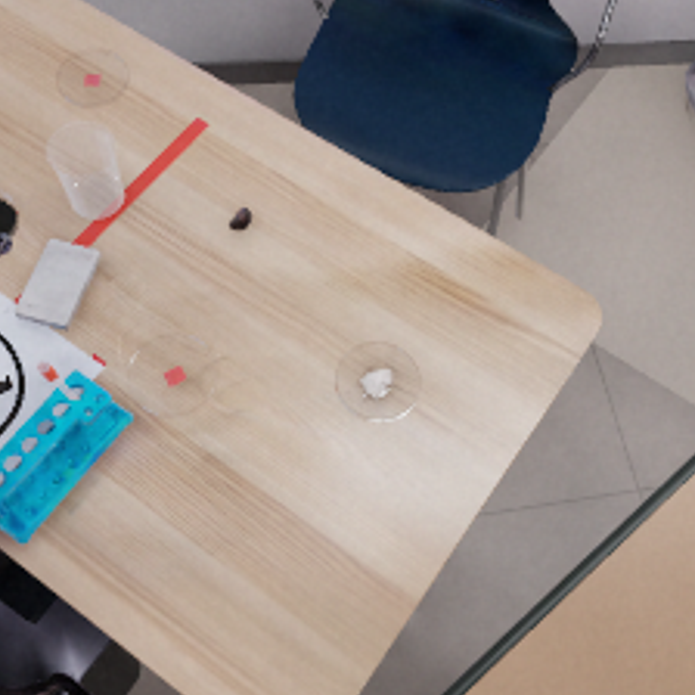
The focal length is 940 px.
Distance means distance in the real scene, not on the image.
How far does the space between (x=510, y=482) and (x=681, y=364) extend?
0.434 metres

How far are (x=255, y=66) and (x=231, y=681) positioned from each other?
1549mm

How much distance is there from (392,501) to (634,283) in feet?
3.844

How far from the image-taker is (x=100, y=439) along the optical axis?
0.962m

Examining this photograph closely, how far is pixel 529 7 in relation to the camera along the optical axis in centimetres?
165.6

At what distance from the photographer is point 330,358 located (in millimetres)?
1030

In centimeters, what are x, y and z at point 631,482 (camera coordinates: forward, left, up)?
(177.2, -52.8, -25.1)

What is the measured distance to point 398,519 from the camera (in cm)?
95.4

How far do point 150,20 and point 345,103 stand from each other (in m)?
0.649

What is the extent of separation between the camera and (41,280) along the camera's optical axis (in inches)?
41.08

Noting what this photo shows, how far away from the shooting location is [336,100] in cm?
155.4

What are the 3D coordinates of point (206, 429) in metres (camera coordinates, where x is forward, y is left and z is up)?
(0.988, 0.149, -0.087)

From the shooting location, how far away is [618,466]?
5.855 ft

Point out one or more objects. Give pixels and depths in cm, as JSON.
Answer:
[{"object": "blue test tube rack", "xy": [41, 488], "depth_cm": 93.5}, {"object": "light grey rectangular block", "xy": [60, 274], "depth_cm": 104.8}, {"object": "clear plastic beaker", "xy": [103, 187], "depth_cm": 104.7}, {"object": "clear petri dish", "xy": [79, 76], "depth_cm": 118.9}]

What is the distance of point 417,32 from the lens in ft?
5.457
